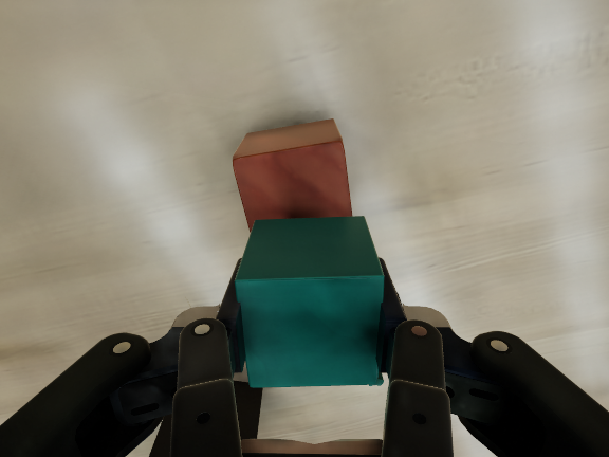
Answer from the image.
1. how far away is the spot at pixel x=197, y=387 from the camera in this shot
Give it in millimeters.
75
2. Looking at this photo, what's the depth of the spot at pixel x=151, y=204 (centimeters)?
22.4
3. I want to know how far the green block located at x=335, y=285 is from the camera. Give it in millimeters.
107
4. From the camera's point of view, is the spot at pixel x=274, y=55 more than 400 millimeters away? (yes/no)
no
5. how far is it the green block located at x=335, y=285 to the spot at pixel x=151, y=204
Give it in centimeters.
15.8
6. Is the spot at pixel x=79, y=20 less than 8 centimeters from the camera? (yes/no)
no
